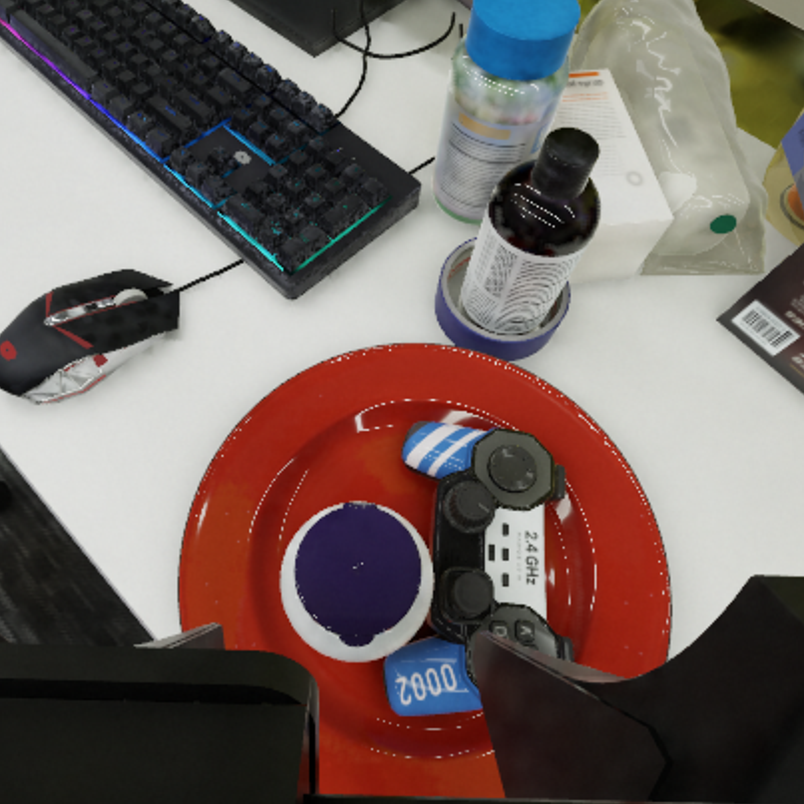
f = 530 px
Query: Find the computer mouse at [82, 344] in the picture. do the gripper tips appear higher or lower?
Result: Lower.
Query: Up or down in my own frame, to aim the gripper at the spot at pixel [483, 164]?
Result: Up.
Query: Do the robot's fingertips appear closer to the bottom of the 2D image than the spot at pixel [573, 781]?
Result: No.
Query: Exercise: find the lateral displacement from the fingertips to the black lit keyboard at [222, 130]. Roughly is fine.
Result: Left 4 inches.
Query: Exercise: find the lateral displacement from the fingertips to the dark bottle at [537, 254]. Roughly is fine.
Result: Right 4 inches.
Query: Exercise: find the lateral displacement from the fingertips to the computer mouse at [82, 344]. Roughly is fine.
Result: Left 7 inches.
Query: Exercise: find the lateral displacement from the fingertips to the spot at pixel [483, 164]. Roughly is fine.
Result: Right 3 inches.
